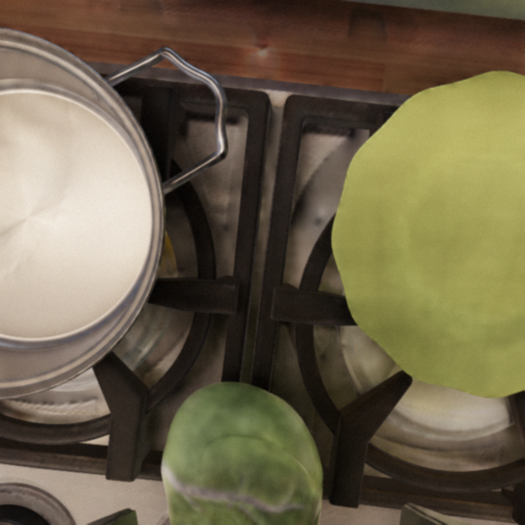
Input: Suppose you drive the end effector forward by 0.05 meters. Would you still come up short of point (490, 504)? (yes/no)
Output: No.
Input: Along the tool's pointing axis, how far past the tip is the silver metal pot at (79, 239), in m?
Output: Approximately 0.054 meters.
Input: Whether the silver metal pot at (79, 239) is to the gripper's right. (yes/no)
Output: No.
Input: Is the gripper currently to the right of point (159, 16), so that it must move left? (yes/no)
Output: Yes.
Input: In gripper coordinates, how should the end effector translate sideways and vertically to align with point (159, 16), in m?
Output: 0.039 meters to the left / 0.124 meters up.
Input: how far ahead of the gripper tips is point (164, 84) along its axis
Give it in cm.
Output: Approximately 8.1 centimeters.
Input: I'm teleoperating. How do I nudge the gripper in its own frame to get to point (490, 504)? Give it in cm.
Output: 7.7 centimeters to the right / 2.8 centimeters down / 2.9 centimeters forward.
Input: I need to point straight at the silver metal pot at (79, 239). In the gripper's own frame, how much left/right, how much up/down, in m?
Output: 0.060 meters to the left / 0.061 meters up.
